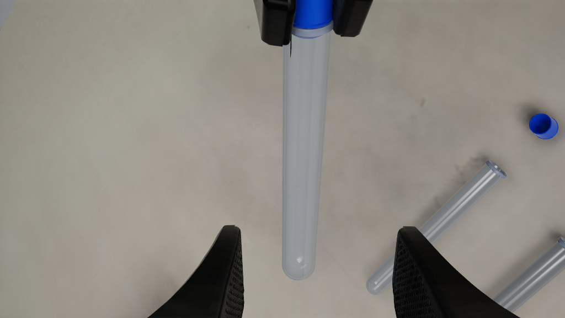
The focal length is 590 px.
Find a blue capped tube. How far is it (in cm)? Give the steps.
Pixel: (304, 175)
Endpoints: (282, 147), (323, 150)
Span in the image = √((323 − 282)² + (150 − 147)²) = 41 px
True span ≈ 1.2 cm
Distance = focal length × true span ÷ span in the image = 590 × 1.2 ÷ 41 = 17.3 cm
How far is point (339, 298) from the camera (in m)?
0.398
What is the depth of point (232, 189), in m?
0.472
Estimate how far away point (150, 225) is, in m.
0.526
